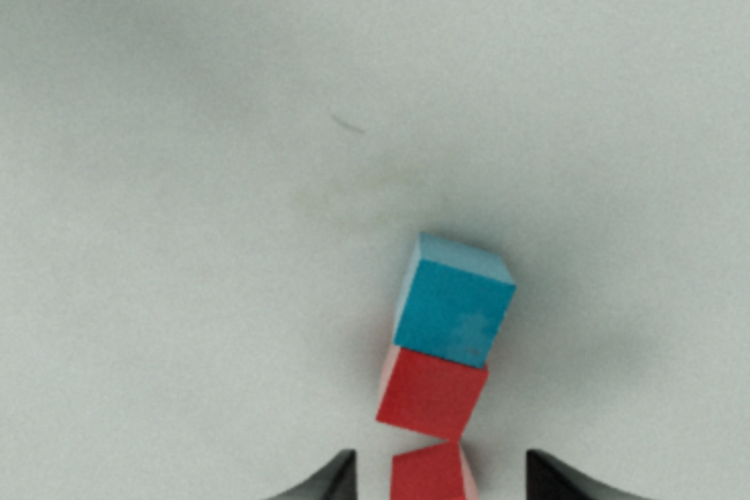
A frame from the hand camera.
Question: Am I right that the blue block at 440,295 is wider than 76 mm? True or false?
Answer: False.

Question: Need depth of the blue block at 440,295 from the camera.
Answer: 171 mm.

